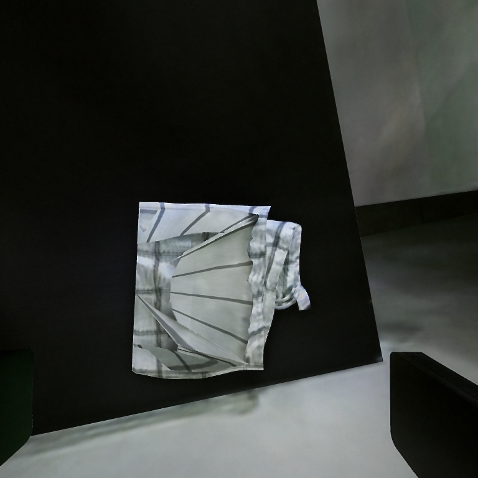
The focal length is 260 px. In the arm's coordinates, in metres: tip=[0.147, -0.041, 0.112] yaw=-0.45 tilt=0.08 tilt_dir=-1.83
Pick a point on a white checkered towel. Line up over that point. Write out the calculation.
White checkered towel: pixel (239, 272)
Spot straight below the gripper: (228, 271)
Error right in the image ≈ 0.009 m
Error up in the image ≈ -0.001 m
Image right, in the arm's axes = (cos(yaw), sin(yaw)) = (cos(-0.45), sin(-0.45)) = (0.900, -0.435)
Image up, in the arm's axes = (-sin(yaw), cos(yaw)) = (0.435, 0.900)
Move = error right × image right + error up × image up = 0.009 × (0.900, -0.435) + (-0.001) × (0.435, 0.900) = (0.008, -0.005) m
Goal = tip + move = (0.147, -0.041) + (0.008, -0.005) = (0.155, -0.046) m
Length of the move = √(0.008² + (-0.005)²) = 0.009 m
Lined up before the move (within 0.02 m)? 0.009 < 0.02, so yes
